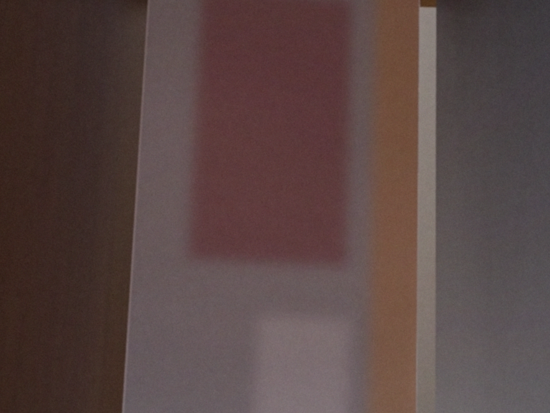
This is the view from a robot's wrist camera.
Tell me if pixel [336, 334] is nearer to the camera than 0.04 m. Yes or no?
no

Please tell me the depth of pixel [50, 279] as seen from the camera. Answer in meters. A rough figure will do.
0.16 m

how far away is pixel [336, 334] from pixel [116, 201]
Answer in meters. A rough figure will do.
0.14 m

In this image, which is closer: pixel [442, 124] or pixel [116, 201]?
pixel [116, 201]

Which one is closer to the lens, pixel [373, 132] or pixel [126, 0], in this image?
pixel [373, 132]

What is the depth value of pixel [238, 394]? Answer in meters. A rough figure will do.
0.09 m

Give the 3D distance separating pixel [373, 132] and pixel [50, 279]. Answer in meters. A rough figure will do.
0.10 m

